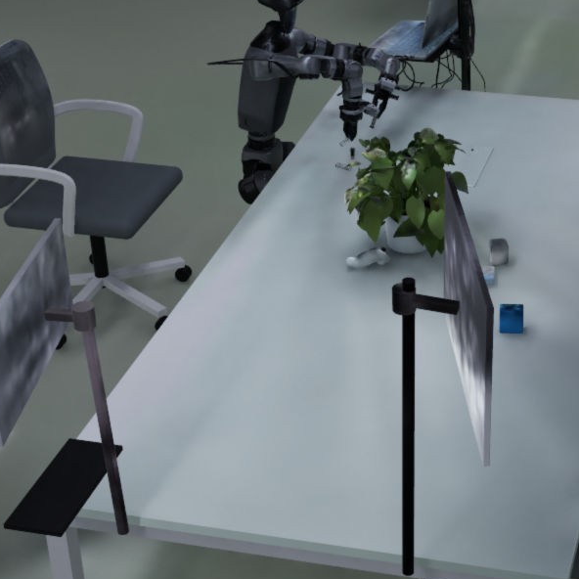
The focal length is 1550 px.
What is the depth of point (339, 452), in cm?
354.5
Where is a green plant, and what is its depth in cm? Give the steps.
Location: (418, 224)
Endpoints: (388, 245), (415, 133)
Span in pixels = √((415 - 388)² + (245 - 133)²) = 115 px
Actual span ≈ 33.3 cm
Distance = focal length · actual span / span in pixels = 1550 · 33.3 / 115 = 448.8 cm
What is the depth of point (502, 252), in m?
4.287
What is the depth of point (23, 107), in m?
5.339
